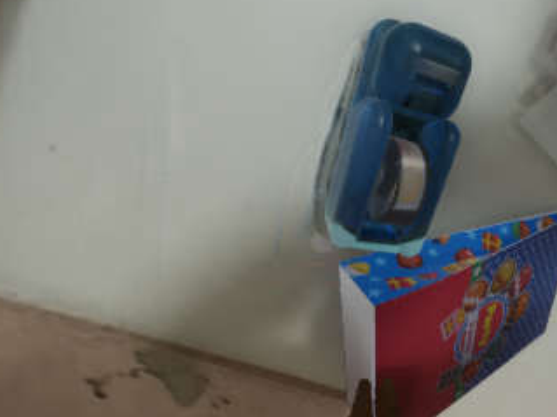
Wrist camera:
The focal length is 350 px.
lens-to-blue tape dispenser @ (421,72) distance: 14.3 centimetres
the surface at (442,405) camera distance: 21.9 centimetres
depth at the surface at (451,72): 14.2 centimetres
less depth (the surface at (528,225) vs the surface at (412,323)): The surface at (412,323)
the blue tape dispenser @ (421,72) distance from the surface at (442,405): 22.1 centimetres
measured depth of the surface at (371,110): 15.6 centimetres
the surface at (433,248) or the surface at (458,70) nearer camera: The surface at (458,70)
